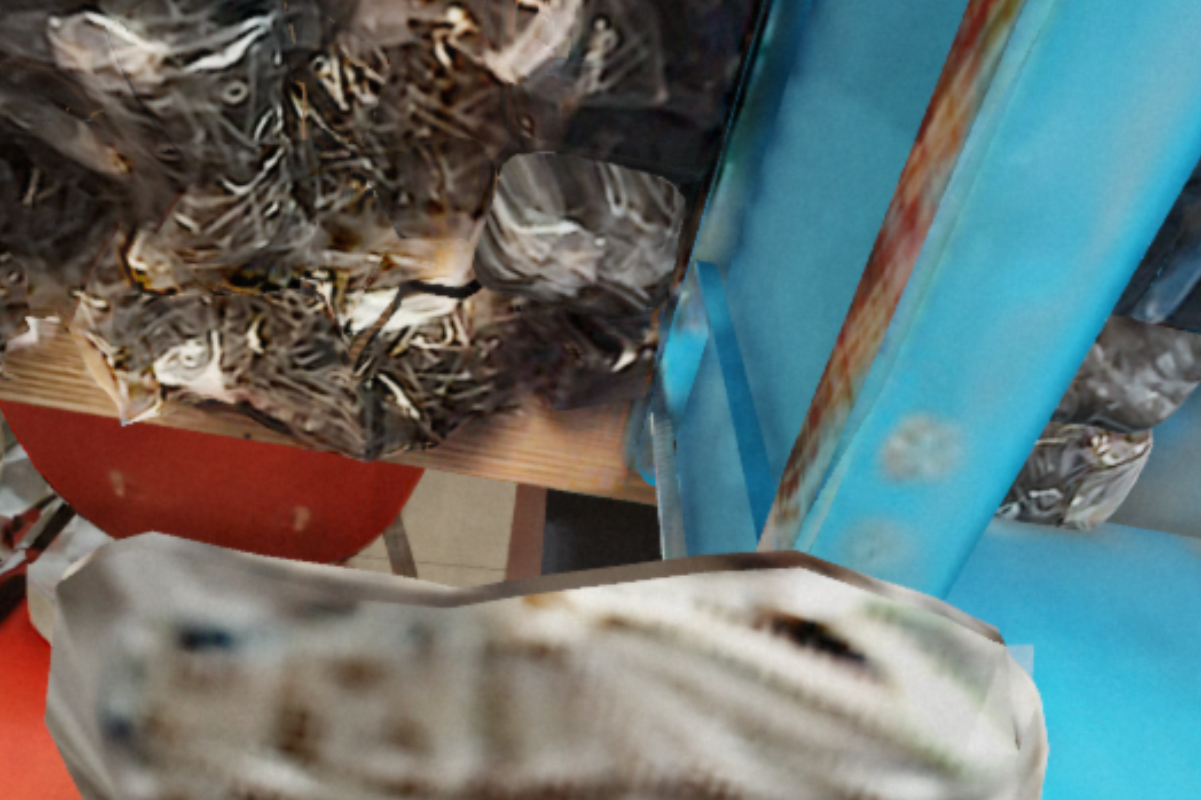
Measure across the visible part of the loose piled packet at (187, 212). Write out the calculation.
Real span: about 7.1 cm
Endpoints: (117, 203), (313, 229)
Apparent span = sqrt((313 - 117)^2 + (229 - 203)^2) = 198 px
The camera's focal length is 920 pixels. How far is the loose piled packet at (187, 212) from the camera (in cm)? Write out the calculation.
Depth = focal length * real span / apparent span = 920 * 7.1 / 198 = 33.0 cm
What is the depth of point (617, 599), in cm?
6.8
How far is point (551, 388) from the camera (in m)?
0.378
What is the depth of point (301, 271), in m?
0.343
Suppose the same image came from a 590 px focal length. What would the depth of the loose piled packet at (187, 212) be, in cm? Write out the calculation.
Depth = focal length * real span / apparent span = 590 * 7.1 / 198 = 21.2 cm
